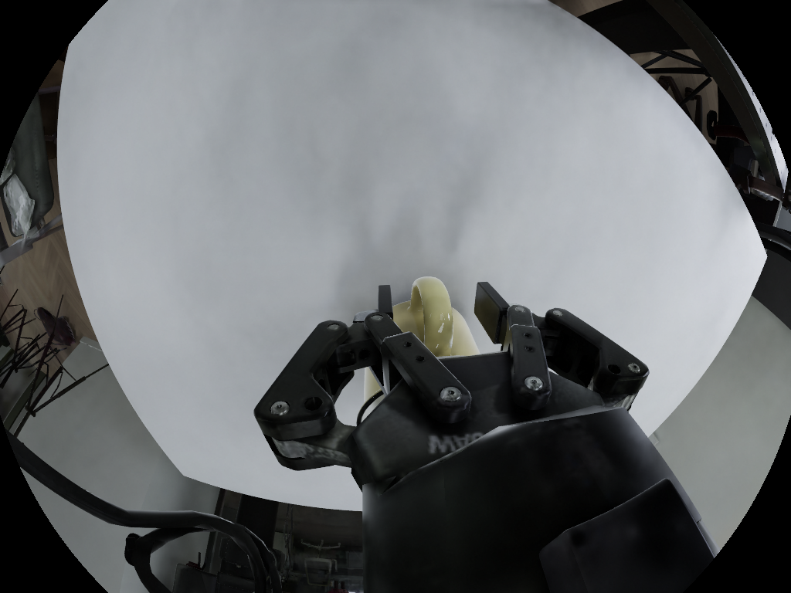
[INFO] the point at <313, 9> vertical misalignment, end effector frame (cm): up by 18.8
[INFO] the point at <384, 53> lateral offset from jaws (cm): left by 2.9
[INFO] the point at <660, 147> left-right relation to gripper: right
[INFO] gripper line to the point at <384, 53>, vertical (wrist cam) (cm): up by 15.2
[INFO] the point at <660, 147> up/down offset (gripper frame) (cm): up by 13.2
